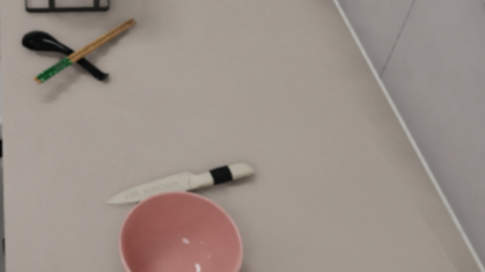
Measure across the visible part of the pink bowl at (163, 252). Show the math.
True span ≈ 14.3 cm
Edges: (118, 241), (242, 241)
Apparent span = 242 − 118 = 124 px
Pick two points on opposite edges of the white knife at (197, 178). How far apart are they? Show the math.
True span ≈ 19.5 cm
Edges: (112, 197), (252, 167)
Apparent span = √((252 − 112)² + (197 − 167)²) = 143 px
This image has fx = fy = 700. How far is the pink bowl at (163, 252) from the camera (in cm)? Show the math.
Depth = focal length × true span / apparent span = 700 × 14.3 / 124 = 80.7 cm
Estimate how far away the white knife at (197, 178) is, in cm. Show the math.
Depth = focal length × true span / apparent span = 700 × 19.5 / 143 = 95.5 cm
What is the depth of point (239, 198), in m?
0.932
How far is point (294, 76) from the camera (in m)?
1.108
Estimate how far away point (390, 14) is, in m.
1.072
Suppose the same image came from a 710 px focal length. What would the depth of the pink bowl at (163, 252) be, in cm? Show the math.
Depth = focal length × true span / apparent span = 710 × 14.3 / 124 = 81.9 cm
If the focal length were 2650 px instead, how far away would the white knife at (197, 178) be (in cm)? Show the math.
Depth = focal length × true span / apparent span = 2650 × 19.5 / 143 = 361.4 cm
